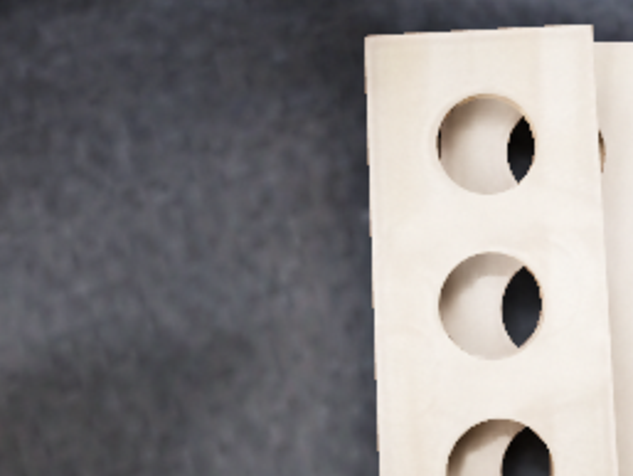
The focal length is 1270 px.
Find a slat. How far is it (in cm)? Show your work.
Location: (419, 94)
Opposite edges: (374, 324), (608, 312)
Size in pixels = √((608 - 374)² + (324 - 312)²) = 234 px
Actual size ≈ 2.8 cm
Distance from the camera = focal length · actual size / size in pixels = 1270 · 2.8 / 234 = 15.2 cm
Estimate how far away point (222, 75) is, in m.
0.171
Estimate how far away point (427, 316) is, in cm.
15.5
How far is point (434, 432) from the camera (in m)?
0.153
